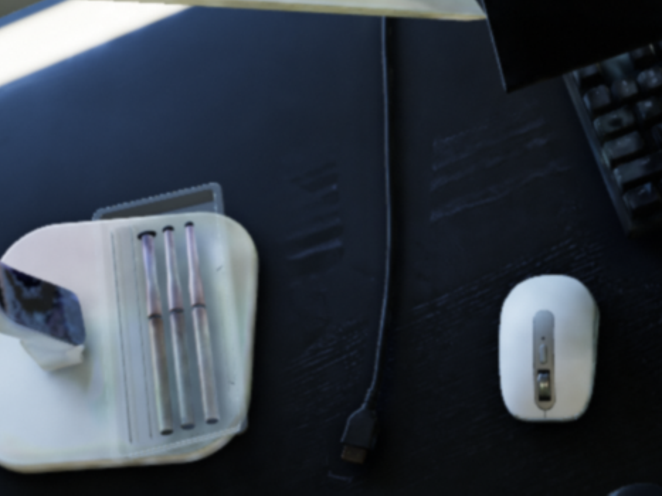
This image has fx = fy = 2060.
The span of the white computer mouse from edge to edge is six centimetres.
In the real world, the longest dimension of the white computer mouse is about nine centimetres.
